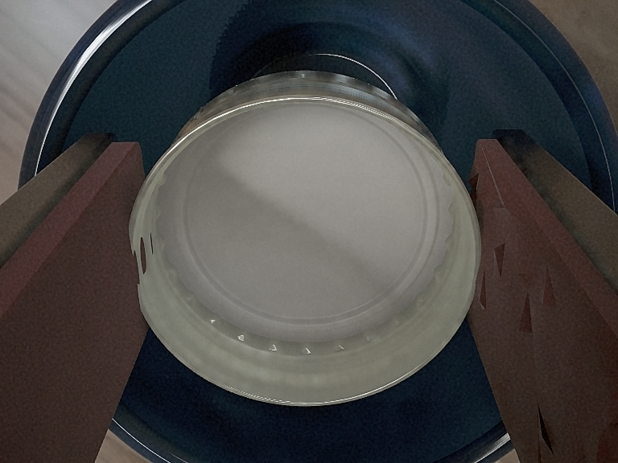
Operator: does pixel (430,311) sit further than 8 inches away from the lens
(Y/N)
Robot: N
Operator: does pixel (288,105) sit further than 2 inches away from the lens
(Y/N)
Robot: Y
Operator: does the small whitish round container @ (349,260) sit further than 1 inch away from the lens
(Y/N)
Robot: Y
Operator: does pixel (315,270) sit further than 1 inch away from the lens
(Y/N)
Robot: Y
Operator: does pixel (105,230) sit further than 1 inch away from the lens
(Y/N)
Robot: Y
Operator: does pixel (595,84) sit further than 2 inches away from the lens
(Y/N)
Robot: Y
